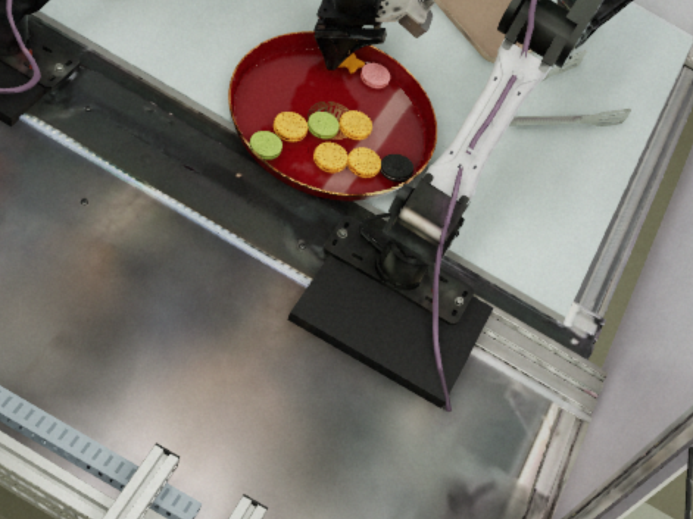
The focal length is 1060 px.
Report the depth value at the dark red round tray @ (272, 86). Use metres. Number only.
1.54
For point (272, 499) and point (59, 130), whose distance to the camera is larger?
point (59, 130)
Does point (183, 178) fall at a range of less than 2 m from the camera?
yes
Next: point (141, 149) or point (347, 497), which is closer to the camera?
point (347, 497)
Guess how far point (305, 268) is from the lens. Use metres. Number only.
1.38
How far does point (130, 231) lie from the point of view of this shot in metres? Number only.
1.35
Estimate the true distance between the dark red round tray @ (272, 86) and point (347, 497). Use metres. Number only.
0.62
